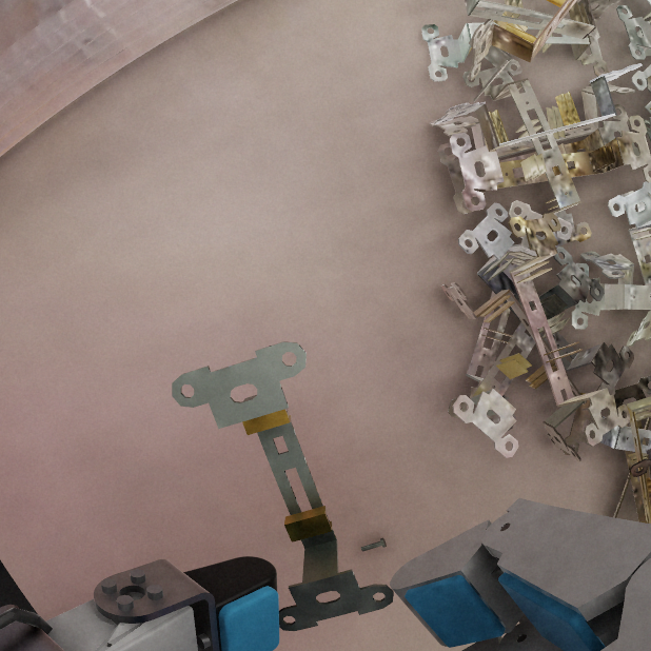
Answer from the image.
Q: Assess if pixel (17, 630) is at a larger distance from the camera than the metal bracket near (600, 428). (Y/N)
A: N.
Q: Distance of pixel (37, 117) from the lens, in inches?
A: 9.9 inches.
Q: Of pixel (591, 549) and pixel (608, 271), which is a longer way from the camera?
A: Pixel (608, 271).
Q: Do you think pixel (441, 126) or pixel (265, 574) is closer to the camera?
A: Pixel (265, 574).
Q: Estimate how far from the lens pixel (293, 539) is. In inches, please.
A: 5.7 inches.
